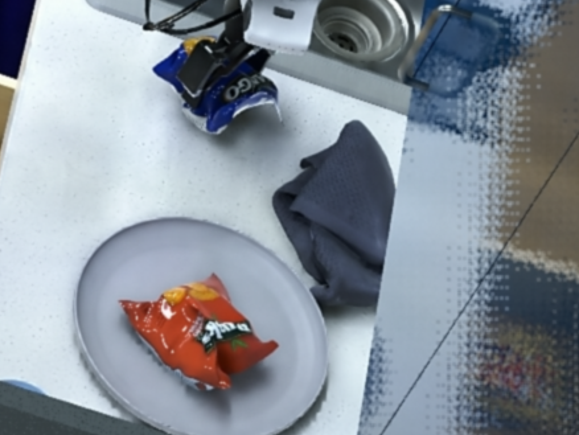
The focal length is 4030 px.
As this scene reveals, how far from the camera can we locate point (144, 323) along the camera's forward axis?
3948mm

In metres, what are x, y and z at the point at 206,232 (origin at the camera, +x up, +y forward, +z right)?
(-0.015, 4.064, -0.083)

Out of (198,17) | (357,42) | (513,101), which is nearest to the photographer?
(513,101)

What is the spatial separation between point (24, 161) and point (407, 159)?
727 mm

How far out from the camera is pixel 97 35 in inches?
164.59

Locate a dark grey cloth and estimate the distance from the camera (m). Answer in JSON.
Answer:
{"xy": [323, 233], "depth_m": 4.092}

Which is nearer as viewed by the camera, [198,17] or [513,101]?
[513,101]

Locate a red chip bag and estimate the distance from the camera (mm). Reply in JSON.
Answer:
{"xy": [179, 319], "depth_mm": 3943}

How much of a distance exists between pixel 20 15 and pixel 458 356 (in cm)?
191.7

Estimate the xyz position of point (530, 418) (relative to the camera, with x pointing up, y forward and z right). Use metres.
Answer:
(-0.137, 2.742, 0.164)

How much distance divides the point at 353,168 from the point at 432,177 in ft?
2.63

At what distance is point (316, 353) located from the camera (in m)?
4.02

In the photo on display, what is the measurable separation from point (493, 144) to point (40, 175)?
1.01 metres

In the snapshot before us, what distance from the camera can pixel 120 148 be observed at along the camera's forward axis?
4.10 m

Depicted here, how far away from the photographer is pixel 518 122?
3064 mm

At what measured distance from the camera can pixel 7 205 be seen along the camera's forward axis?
4.01 m

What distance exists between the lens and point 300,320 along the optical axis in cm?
404.3

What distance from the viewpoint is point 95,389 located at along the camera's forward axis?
3.92m

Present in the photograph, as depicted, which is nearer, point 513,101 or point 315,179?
point 513,101
